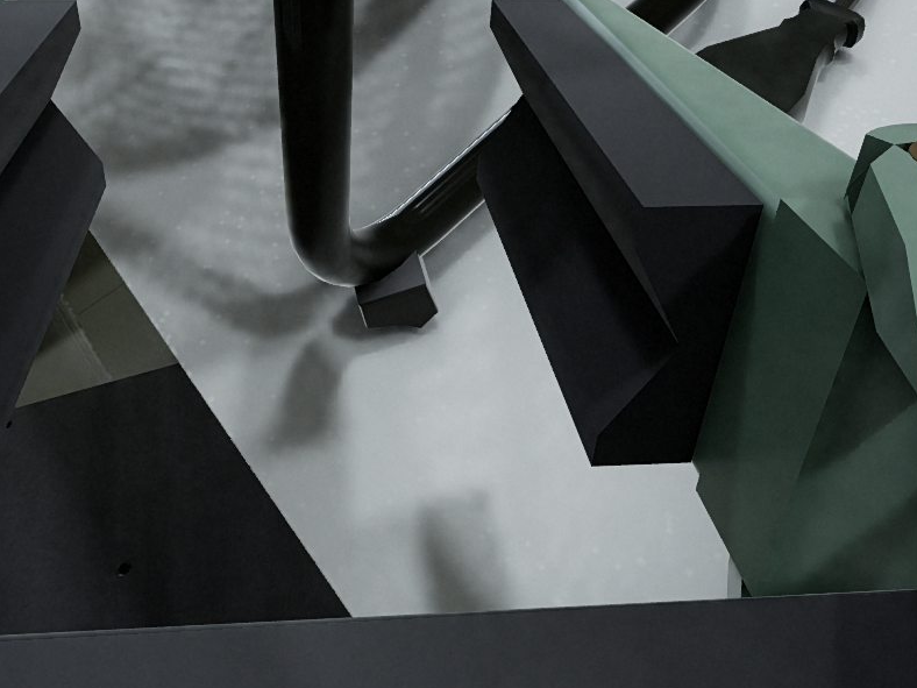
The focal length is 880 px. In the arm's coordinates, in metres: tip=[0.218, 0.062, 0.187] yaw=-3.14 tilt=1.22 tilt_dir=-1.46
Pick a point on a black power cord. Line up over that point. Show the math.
Black power cord: at (765, 71)
Where the gripper would land: (432, 436)
Gap right in the image ~ 0.081 m
Gap up in the image ~ 0.066 m
Image right, in the arm's axes = (cos(yaw), sin(yaw)) = (cos(-3.14), sin(-3.14)) = (-1.000, -0.002)
Image up, in the arm's axes = (-sin(yaw), cos(yaw)) = (0.002, -1.000)
Move = gap right * image right + gap up * image up = 0.081 * (-1.000, -0.002) + 0.066 * (0.002, -1.000) = (-0.081, -0.066) m
New position = tip + move = (0.218, 0.062) + (-0.081, -0.066) = (0.137, -0.004) m
Length of the move = sqrt((-0.081)**2 + (-0.066)**2) = 0.104 m
Lined up before the move (within 0.02 m)? 0.104 >= 0.02, so no
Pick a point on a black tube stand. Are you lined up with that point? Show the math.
Black tube stand: at (318, 182)
Where the gripper would land: (432, 436)
Gap right in the image ~ -0.007 m
Gap up in the image ~ 0.021 m
Image right, in the arm's axes = (cos(yaw), sin(yaw)) = (cos(-3.14), sin(-3.14)) = (-1.000, -0.002)
Image up, in the arm's axes = (-sin(yaw), cos(yaw)) = (0.002, -1.000)
Move = gap right * image right + gap up * image up = -0.007 * (-1.000, -0.002) + 0.021 * (0.002, -1.000) = (0.007, -0.021) m
New position = tip + move = (0.218, 0.062) + (0.007, -0.021) = (0.225, 0.041) m
Length of the move = sqrt(0.007**2 + (-0.021)**2) = 0.022 m
Lined up (within 0.02 m)? 0.022 >= 0.02, so no
